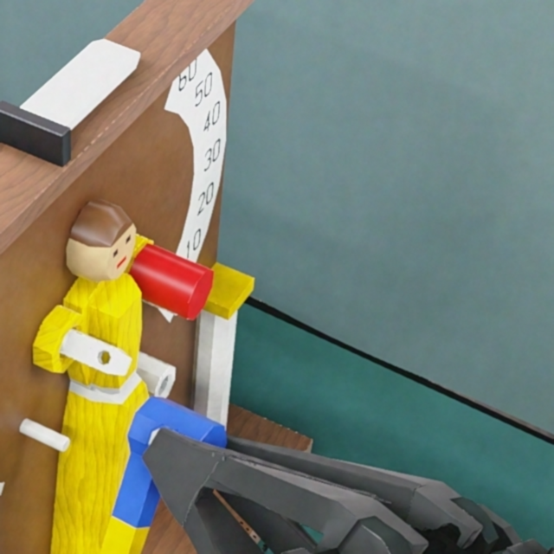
1. Tell me which of pixel (119, 444) and pixel (389, 254) is more distant from the lens.
pixel (389, 254)
2. Can you estimate how far pixel (288, 335) is from pixel (237, 148)?
10.1 centimeters
3. Under 100 centimeters from the camera, pixel (288, 335)?
yes
4. Need to know the nearer one: pixel (44, 531) or pixel (258, 542).
pixel (44, 531)
